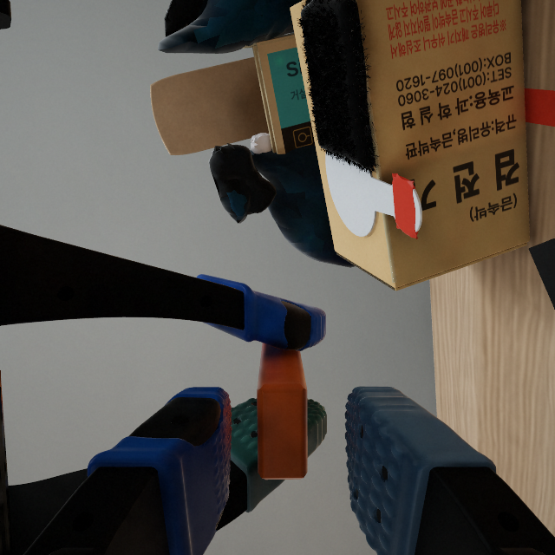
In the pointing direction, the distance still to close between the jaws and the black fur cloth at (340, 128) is 21.3 centimetres.
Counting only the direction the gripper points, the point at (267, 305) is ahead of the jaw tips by 1.9 centimetres.
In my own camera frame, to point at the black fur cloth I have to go up.
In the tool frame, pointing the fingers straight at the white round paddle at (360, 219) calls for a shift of 5.0 centimetres right and 4.0 centimetres down.
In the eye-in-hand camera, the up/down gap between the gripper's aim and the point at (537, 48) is 5.8 centimetres up.
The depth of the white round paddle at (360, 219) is 32.4 centimetres.
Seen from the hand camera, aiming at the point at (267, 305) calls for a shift up.
